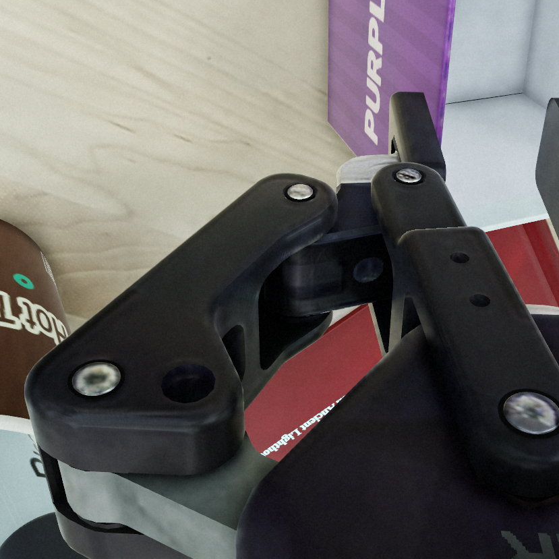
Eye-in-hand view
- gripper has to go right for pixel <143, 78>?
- no
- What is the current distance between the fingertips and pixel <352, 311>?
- Estimated at 11.6 centimeters.
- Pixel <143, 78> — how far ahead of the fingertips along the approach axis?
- I'd say 7.0 centimeters.
